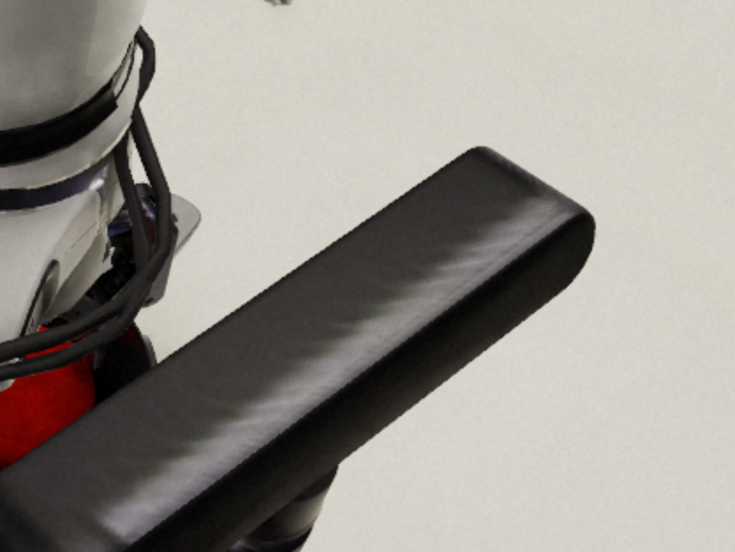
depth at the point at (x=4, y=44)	13 in
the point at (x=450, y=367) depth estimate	13 in
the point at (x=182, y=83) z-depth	31 in
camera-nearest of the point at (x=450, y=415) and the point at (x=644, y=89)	The point at (x=450, y=415)
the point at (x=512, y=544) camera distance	26 in
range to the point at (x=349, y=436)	12 in
